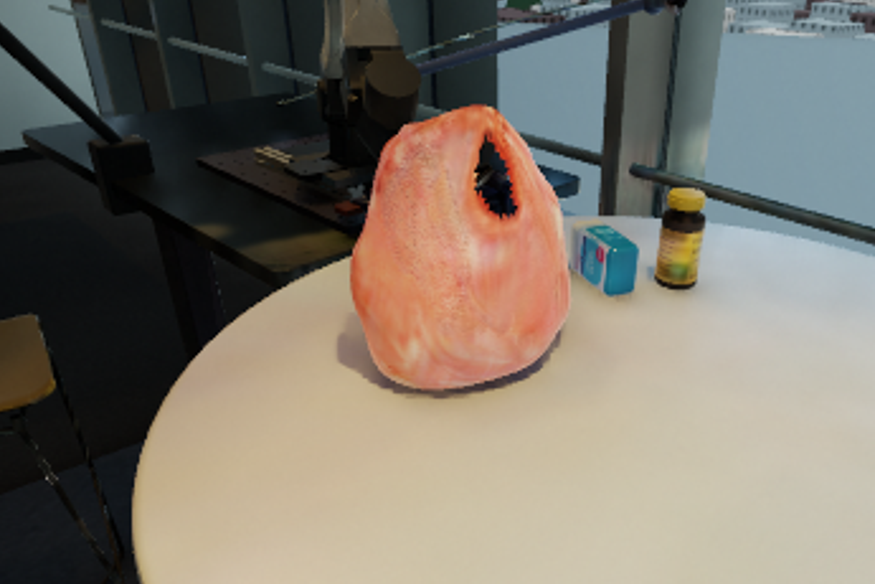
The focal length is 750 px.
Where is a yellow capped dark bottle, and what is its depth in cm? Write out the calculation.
Pixel: (670, 267)
Edges: (673, 288), (685, 211)
Span in pixels = √((685 - 673)² + (288 - 211)²) = 78 px
True span ≈ 8.8 cm
Distance from the camera = focal length · true span / span in pixels = 750 · 8.8 / 78 = 84.6 cm
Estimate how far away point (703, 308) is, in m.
0.82
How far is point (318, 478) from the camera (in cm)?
54.8
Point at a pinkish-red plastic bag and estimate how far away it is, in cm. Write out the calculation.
Pixel: (432, 316)
Edges: (423, 122), (488, 380)
Span in pixels = √((488 - 423)² + (380 - 122)²) = 266 px
True span ≈ 22.0 cm
Distance from the camera = focal length · true span / span in pixels = 750 · 22.0 / 266 = 62.0 cm
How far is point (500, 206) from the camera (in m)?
1.18
